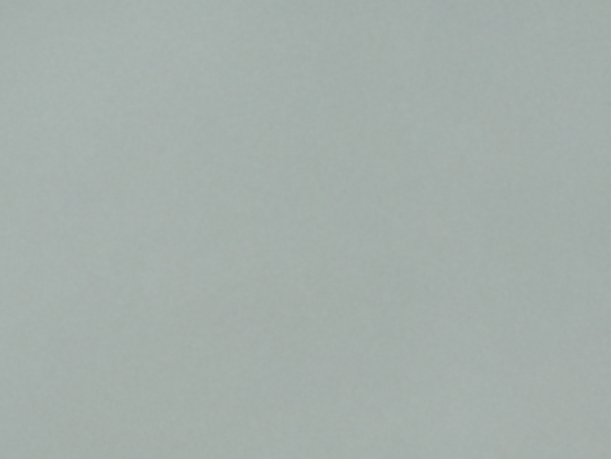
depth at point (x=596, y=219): 328 millimeters.
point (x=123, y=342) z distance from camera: 330 millimeters.
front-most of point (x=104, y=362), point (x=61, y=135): Point (x=104, y=362).
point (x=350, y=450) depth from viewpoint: 299 millimeters.
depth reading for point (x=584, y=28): 371 millimeters.
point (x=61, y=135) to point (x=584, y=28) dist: 111 millimeters.
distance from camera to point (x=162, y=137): 374 millimeters.
